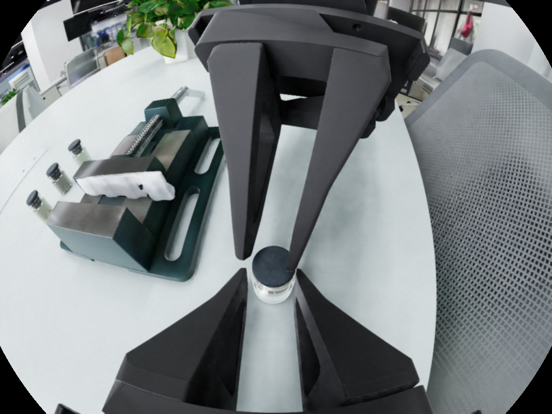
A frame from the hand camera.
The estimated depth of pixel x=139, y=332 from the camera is 0.092 m.
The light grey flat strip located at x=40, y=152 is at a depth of 0.214 m.
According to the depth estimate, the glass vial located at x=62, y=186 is 0.148 m from the camera.
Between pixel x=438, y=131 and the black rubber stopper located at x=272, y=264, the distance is 0.249 m.
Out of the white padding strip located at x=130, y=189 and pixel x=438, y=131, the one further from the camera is pixel x=438, y=131.
